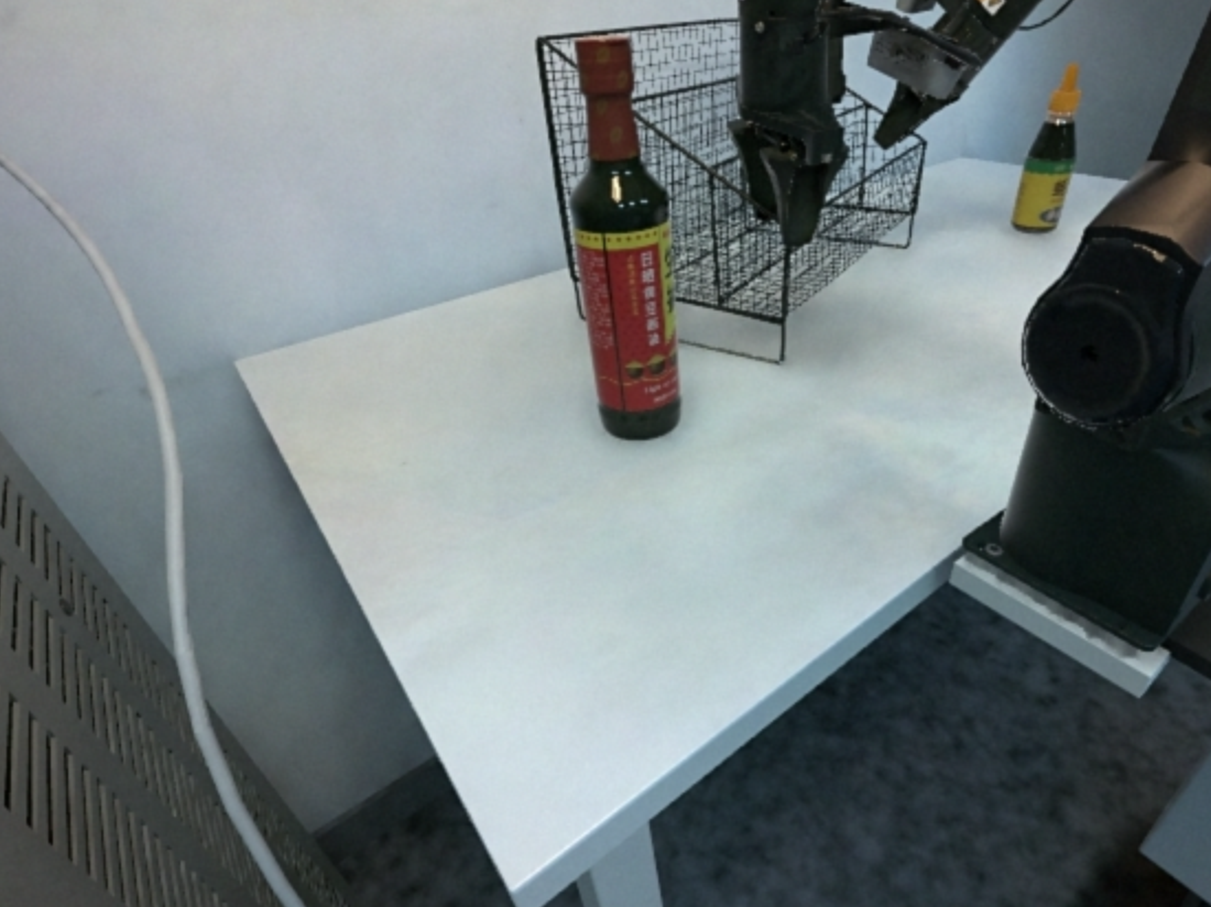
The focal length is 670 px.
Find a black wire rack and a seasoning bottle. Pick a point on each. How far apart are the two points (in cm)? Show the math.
Black wire rack: at (751, 357), depth ≈ 58.4 cm
Seasoning bottle: at (613, 205), depth ≈ 38.6 cm
Offset in the image plane ≈ 11.1 cm
Depth offset = 58.4 - 38.6 = 19.8 cm
Total distance = √(offset in the image plane² + depth offset²) = √(11.1² + 19.8²) = 22.7 cm
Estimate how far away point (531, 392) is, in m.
0.553
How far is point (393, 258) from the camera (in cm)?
67.8
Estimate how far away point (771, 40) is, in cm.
39.9
